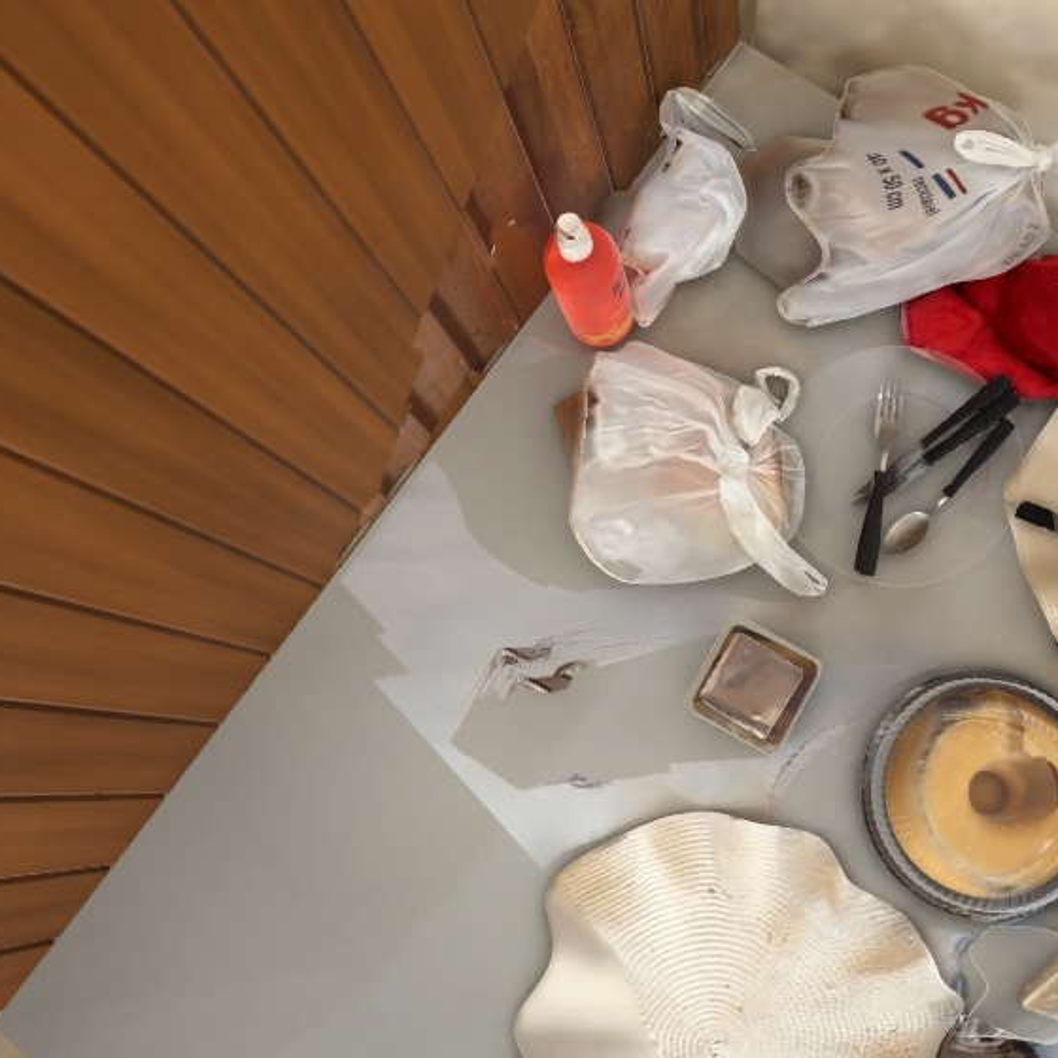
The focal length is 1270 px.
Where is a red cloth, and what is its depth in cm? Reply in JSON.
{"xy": [1051, 341], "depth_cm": 118.2}
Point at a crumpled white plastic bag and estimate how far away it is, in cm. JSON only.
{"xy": [682, 210], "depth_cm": 113.5}
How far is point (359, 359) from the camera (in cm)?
100.8
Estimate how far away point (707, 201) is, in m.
1.134
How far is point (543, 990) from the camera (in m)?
1.104
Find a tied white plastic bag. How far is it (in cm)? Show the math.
Pixel: (947, 218)
Edges: (914, 66), (976, 279)
Size in the image = sqrt((976 - 914)^2 + (279 - 66)^2) = 222 px
True size: about 19.9 cm
Depth = focal length * true size / size in the image = 1270 * 19.9 / 222 = 113.8 cm
